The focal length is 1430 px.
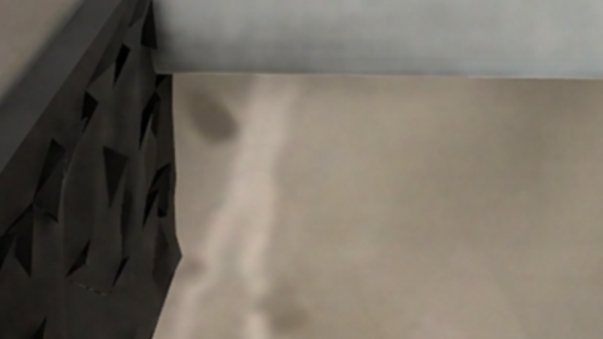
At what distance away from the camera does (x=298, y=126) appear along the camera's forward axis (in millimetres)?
138

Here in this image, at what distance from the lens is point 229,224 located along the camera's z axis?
0.463 feet

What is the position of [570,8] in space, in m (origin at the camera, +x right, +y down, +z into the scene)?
(0.016, -0.009, 0.084)

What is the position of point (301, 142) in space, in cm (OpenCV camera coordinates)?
(0.0, -0.3, 13.9)

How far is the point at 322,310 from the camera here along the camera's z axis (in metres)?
0.143

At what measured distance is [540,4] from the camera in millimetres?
84

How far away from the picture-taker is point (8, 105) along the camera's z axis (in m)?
0.063

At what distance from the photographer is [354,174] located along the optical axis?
13.9 cm

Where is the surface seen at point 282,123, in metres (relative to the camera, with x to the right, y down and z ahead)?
(-0.002, -0.004, 0.138)

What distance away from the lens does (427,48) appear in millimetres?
85

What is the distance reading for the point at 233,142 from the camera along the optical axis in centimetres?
13.9

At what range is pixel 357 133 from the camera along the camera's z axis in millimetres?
138
